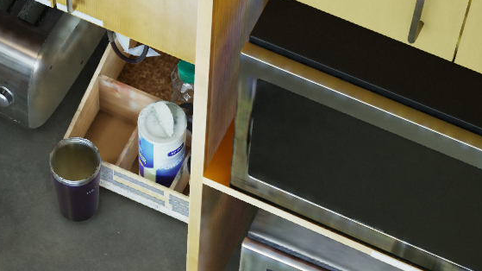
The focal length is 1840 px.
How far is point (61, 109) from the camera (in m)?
3.151
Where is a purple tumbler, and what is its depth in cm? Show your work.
Pixel: (79, 188)
Opposite edges: (51, 179), (99, 179)
Span in pixels = 99 − 51 = 48 px
Physical span ≈ 7.7 cm
Distance = focal length × physical span / span in pixels = 1840 × 7.7 / 48 = 295.2 cm
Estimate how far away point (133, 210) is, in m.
3.059
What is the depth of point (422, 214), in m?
2.284
